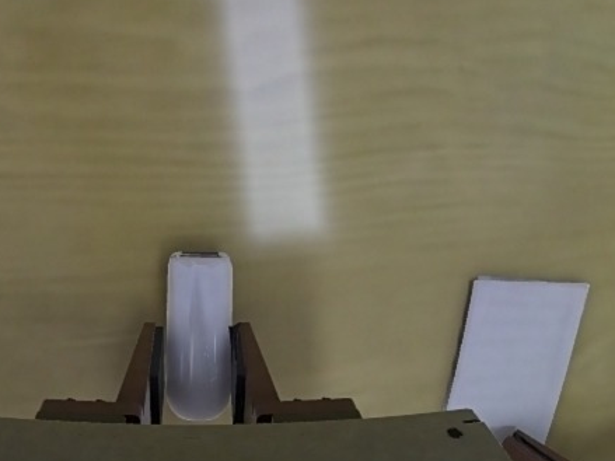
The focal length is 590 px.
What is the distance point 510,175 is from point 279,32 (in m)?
0.125

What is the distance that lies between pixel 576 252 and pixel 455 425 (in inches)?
7.03

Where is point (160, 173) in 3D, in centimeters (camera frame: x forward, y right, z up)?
(23.6, -6.0, 2.3)

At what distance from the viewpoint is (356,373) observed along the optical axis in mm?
275

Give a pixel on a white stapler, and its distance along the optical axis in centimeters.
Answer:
(192,384), 20.2 centimeters

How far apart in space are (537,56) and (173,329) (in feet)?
0.661

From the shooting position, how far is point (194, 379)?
0.663ft

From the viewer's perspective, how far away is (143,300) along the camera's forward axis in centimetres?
24.7

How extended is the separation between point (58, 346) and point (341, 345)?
128 mm

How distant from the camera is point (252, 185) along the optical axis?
0.803ft

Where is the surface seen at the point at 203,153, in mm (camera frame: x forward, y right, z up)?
(238, -42, 31)

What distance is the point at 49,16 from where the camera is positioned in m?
0.212

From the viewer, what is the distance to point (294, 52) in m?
0.236

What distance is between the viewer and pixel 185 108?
232mm

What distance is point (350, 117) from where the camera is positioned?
247 millimetres
